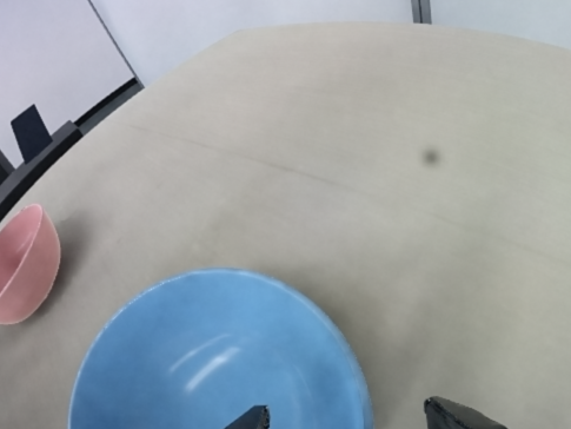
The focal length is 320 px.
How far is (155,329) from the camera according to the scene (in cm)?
14.6

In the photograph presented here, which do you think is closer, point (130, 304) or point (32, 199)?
point (130, 304)

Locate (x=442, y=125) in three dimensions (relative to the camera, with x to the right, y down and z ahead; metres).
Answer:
(0.133, -0.077, 0.242)

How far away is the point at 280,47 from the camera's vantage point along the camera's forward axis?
0.495 metres

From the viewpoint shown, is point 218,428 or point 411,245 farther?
point 411,245

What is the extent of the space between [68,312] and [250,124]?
10.20 inches

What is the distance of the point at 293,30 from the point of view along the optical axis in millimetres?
561

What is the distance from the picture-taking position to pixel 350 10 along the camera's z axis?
26.42 inches

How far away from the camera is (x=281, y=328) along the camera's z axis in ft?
0.457

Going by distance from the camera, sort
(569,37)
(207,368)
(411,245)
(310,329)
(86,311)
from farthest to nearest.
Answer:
1. (569,37)
2. (86,311)
3. (411,245)
4. (207,368)
5. (310,329)

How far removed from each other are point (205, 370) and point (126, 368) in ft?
0.139

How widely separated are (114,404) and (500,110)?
36.2cm

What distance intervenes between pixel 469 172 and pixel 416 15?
0.569 meters

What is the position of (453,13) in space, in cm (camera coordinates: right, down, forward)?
(34.8, -43.1, 51.3)

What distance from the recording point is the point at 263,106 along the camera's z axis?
1.151ft

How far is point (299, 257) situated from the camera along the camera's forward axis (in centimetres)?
19.7

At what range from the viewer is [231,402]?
0.465 ft
